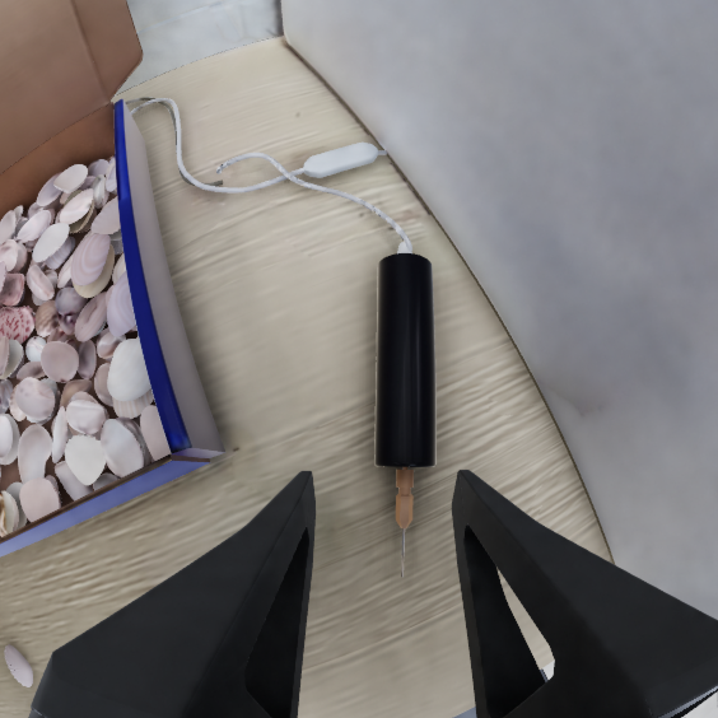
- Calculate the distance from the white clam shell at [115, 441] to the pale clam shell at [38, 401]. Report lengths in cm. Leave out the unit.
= 4.9
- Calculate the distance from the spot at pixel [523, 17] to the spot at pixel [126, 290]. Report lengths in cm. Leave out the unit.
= 18.2
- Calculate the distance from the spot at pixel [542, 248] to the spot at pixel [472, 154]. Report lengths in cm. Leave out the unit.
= 4.7
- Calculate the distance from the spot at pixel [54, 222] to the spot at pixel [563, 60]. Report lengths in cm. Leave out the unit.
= 26.7
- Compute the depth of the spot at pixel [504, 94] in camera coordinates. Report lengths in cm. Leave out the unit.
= 10.0
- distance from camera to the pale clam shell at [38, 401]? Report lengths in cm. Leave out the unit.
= 13.4
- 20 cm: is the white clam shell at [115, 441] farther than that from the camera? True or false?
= False
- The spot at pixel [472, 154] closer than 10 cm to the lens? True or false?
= False
